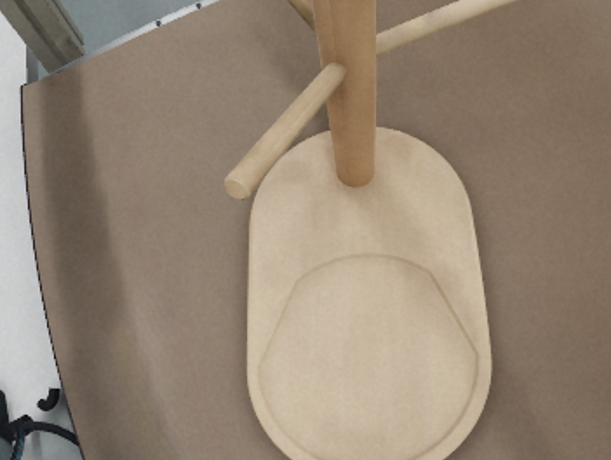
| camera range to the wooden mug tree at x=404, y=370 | 24.8 cm |
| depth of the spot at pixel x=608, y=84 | 30.4 cm |
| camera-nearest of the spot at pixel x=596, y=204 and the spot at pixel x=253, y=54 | the spot at pixel x=596, y=204 |
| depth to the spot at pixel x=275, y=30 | 35.7 cm |
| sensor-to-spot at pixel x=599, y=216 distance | 27.0 cm |
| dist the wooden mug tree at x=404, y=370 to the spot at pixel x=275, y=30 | 27.1 cm |
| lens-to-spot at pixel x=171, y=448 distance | 25.1 cm |
